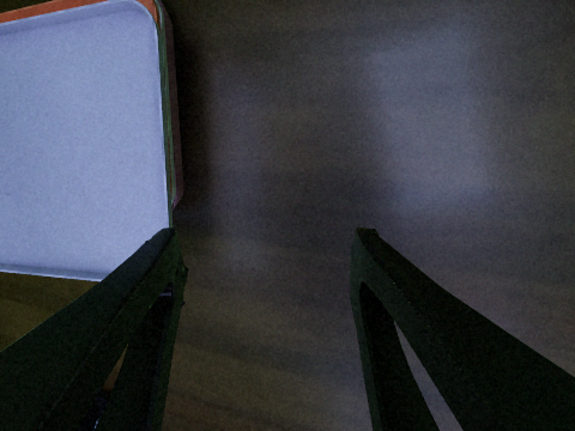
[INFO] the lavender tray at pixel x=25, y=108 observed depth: 30 centimeters
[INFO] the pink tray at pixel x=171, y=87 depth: 34 centimeters
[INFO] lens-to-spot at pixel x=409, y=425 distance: 8 centimeters
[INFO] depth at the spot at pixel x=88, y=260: 31 centimeters
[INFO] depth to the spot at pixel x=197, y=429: 45 centimeters
